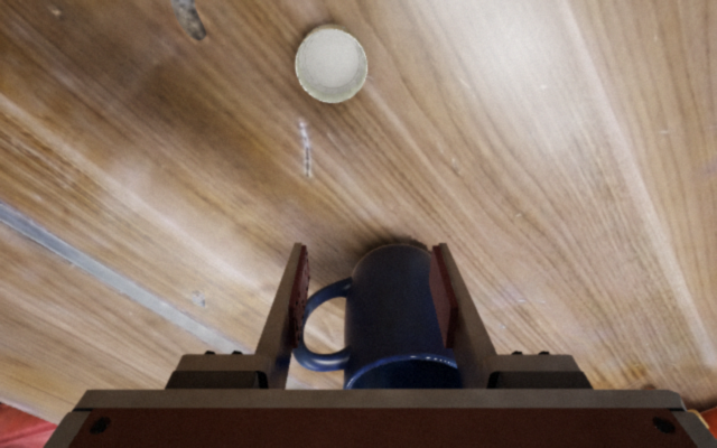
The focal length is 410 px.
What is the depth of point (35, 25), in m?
0.218
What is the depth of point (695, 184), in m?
0.282
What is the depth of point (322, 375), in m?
0.416
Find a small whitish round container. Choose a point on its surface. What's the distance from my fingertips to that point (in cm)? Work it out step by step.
Where the fingertips would meet: pixel (370, 263), depth ~ 19.0 cm
Small whitish round container: pixel (340, 59), depth ~ 22.9 cm
Forward = object depth - fingertip depth = 22.9 - 19.0 = 3.9 cm
Right of the fingertips ~ -1.6 cm
Down from the fingertips ~ -11.1 cm
Total distance = sqrt(forward**2 + right**2 + down**2) = sqrt(3.9**2 + (-1.6)**2 + (-11.1)**2) = 11.9 cm
